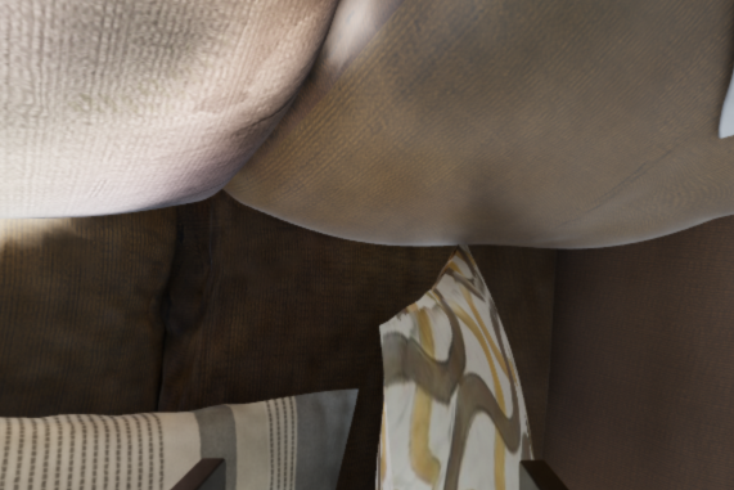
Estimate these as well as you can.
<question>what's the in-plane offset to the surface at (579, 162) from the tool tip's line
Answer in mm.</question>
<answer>right by 139 millimetres, then up by 144 millimetres</answer>
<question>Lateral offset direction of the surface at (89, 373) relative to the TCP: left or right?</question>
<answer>left</answer>
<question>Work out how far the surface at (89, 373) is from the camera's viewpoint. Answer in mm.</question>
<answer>roughly 471 millimetres</answer>
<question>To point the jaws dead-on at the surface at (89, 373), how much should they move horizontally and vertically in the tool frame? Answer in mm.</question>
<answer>left by 253 millimetres, then down by 20 millimetres</answer>
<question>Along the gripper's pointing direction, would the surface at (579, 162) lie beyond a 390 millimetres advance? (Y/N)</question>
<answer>N</answer>
